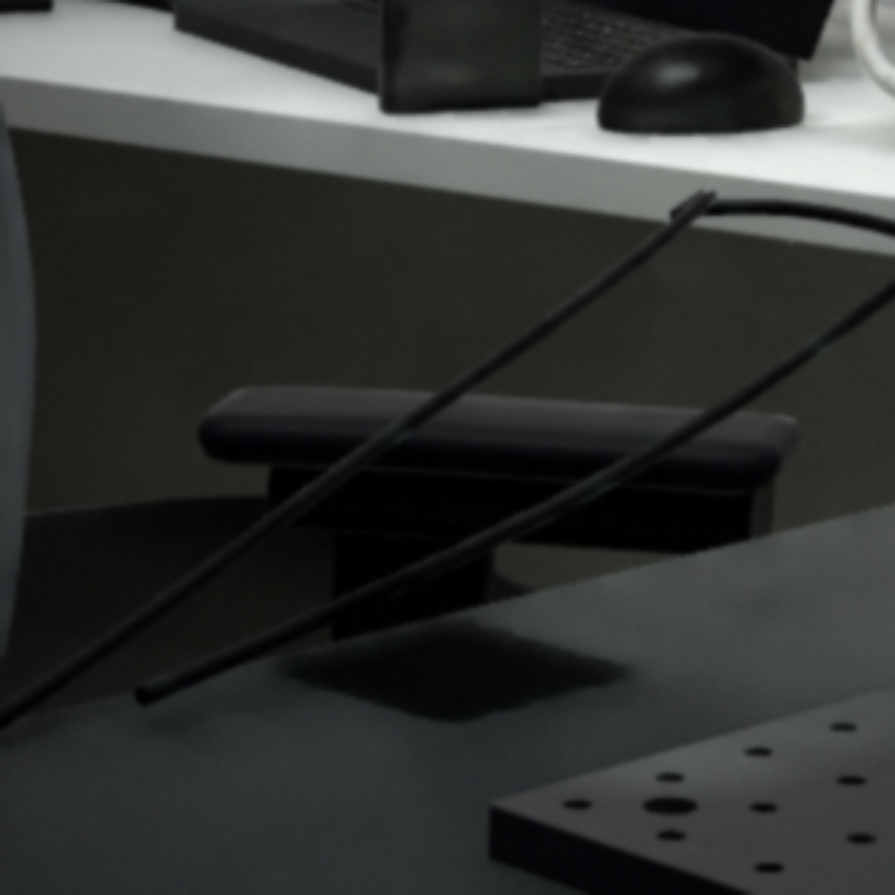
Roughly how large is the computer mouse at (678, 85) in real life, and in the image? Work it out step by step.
Real span ≈ 9.3 cm
Endpoints: (605, 85), (800, 85)
Span in the image = 800 - 605 = 195 px
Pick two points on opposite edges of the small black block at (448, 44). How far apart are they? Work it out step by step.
Real span ≈ 8.0 cm
Endpoints: (378, 47), (542, 41)
Span in the image = √((542 - 378)² + (47 - 41)²) = 164 px
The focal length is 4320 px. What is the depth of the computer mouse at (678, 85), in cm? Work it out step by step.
Depth = focal length × real span / span in the image = 4320 × 9.3 / 195 = 206.0 cm
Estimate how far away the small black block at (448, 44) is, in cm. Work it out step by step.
Depth = focal length × real span / span in the image = 4320 × 8.0 / 164 = 210.7 cm
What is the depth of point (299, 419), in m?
1.613
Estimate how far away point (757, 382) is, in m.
1.081
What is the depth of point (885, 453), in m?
2.811
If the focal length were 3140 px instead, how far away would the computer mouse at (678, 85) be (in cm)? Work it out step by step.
Depth = focal length × real span / span in the image = 3140 × 9.3 / 195 = 149.8 cm
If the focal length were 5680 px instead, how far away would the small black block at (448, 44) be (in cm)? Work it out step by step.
Depth = focal length × real span / span in the image = 5680 × 8.0 / 164 = 277.1 cm
